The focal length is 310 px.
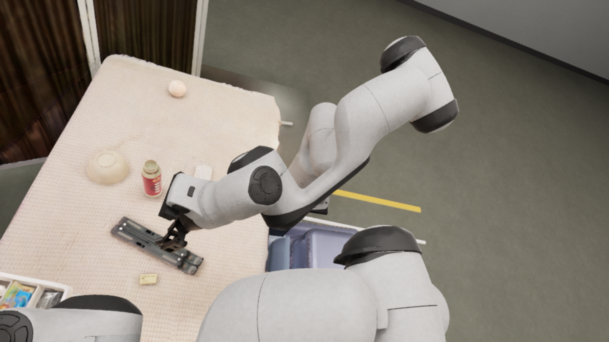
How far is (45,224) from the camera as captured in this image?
88.0cm

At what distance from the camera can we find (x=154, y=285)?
89.9 centimetres

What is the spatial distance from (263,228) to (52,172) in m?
0.67

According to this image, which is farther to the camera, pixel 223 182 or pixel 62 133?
pixel 62 133

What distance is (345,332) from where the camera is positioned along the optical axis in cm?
29.9

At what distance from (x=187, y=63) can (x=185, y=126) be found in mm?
792

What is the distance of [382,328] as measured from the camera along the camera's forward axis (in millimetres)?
353

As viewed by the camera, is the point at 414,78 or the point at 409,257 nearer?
the point at 409,257

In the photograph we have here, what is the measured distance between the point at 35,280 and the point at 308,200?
1.871ft

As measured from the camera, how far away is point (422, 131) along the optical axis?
0.69 metres

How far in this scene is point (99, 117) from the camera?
1092 mm

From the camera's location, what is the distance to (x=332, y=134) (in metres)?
0.86

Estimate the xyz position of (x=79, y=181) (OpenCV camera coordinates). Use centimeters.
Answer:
(-68.9, 3.2, 96.7)

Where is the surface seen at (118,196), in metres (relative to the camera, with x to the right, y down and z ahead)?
(-0.582, 0.081, 0.984)

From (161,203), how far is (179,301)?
1.017 ft

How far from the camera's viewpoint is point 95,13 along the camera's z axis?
1068 millimetres

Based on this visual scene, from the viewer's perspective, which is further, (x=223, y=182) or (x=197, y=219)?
(x=197, y=219)
